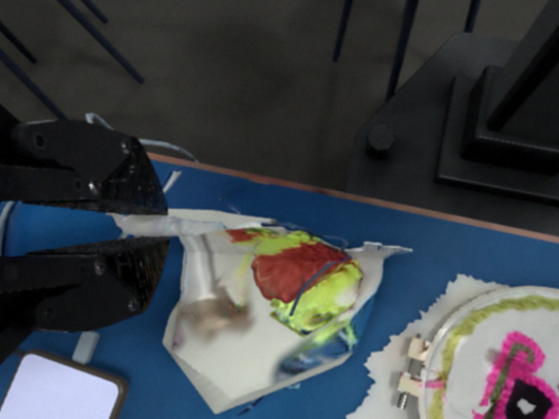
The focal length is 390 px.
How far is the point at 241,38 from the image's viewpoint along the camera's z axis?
4.109ft

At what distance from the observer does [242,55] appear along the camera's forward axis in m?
1.235

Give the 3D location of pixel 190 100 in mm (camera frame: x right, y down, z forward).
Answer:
(-247, -306, 1214)

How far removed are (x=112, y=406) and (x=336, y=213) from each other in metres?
0.196

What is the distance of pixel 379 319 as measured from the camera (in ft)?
0.876

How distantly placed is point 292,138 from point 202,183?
0.844m

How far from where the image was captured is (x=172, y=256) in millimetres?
302

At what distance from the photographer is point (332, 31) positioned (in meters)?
1.219

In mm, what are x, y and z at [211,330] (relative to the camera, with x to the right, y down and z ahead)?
(-46, 88, 276)

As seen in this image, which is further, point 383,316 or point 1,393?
point 1,393

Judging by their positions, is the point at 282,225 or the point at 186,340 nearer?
the point at 282,225

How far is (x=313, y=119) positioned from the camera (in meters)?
1.144

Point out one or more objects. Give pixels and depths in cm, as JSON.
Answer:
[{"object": "embroidery hoop", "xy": [532, 414], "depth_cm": 21.5}]

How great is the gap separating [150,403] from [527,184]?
71.0 cm

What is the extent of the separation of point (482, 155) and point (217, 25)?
92.2 cm

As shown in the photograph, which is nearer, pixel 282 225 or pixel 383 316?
pixel 282 225

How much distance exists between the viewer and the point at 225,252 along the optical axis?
0.289 m

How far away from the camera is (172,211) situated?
0.241m
